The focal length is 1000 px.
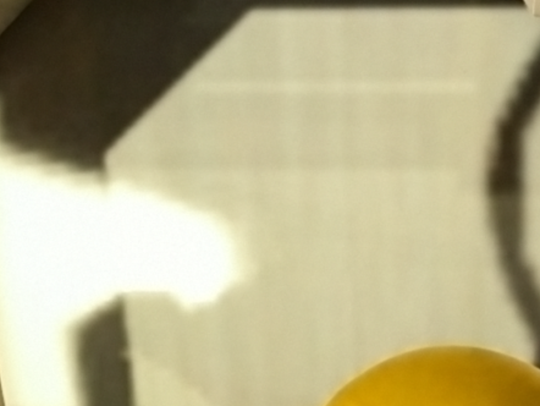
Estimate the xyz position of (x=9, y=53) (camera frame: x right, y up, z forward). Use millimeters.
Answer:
(-54, 32, 218)

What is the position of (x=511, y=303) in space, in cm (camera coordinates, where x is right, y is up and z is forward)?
(5.6, -2.3, 22.6)

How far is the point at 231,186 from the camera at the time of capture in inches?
8.79

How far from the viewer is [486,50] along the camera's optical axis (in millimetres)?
205

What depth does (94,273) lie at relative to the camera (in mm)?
236

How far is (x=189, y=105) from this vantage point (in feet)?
0.714

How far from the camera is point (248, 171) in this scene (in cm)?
22.2

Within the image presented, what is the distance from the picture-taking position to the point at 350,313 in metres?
0.232

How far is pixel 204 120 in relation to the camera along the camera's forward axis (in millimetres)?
218

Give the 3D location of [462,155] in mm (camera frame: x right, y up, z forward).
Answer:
(42, 10, 214)

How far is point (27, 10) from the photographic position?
0.214 meters

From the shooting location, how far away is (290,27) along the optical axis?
208 millimetres
